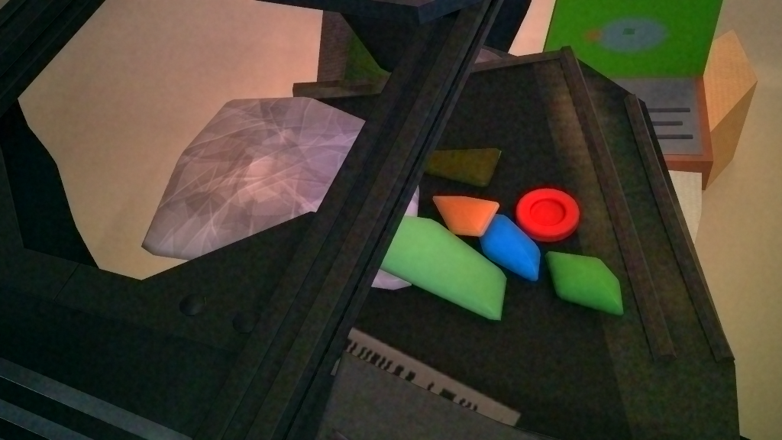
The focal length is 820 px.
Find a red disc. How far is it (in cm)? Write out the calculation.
Pixel: (562, 216)
Edge pixels: (515, 215), (578, 215)
Size in the image = 578 − 515 = 63 px
True size ≈ 3.1 cm
Distance from the camera = focal length × true size ÷ size in the image = 820 × 3.1 ÷ 63 = 40.3 cm
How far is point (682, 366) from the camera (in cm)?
36.2
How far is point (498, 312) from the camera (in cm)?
38.2
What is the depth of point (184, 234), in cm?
41.8
